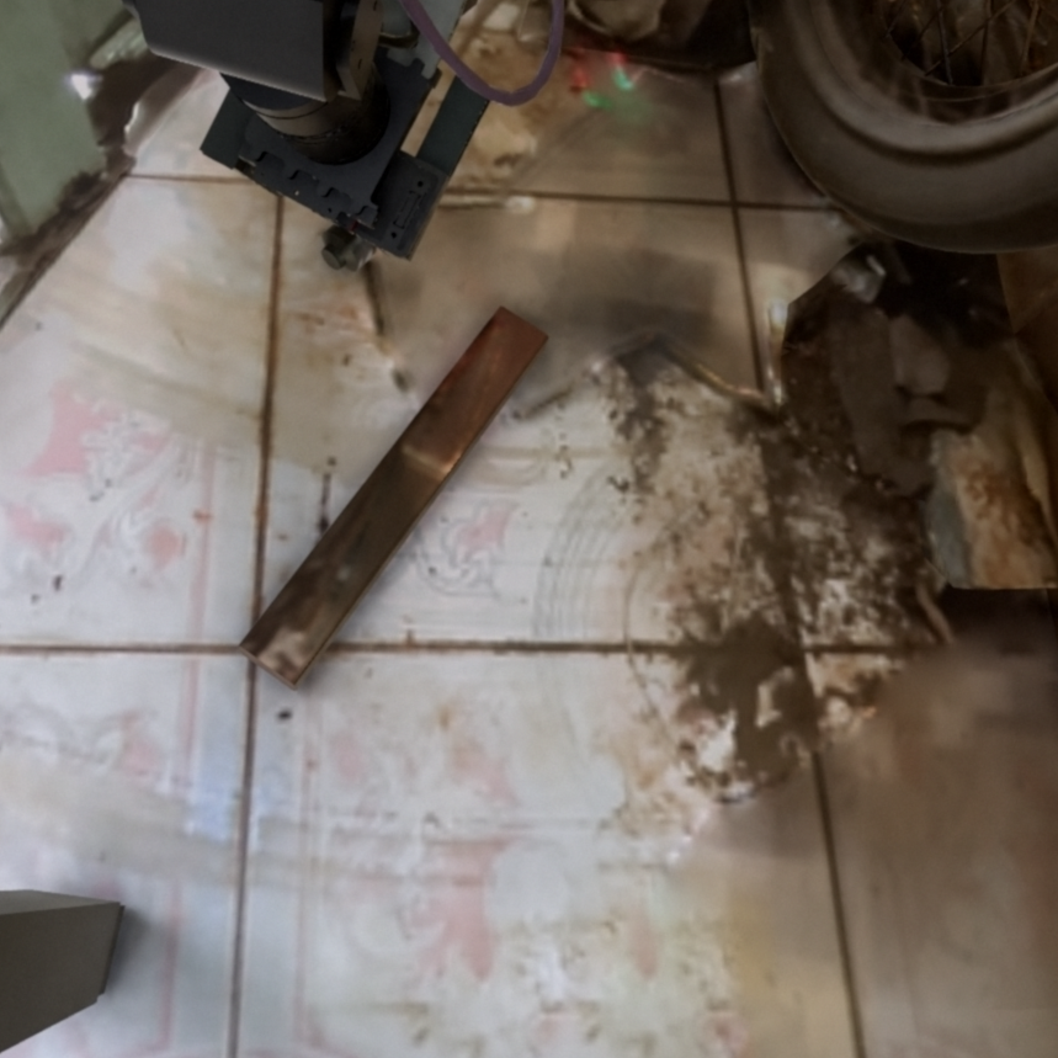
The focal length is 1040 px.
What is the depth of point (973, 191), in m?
0.55
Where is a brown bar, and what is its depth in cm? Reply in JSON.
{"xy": [413, 487], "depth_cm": 57.8}
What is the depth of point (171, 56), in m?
0.38
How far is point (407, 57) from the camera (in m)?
0.53
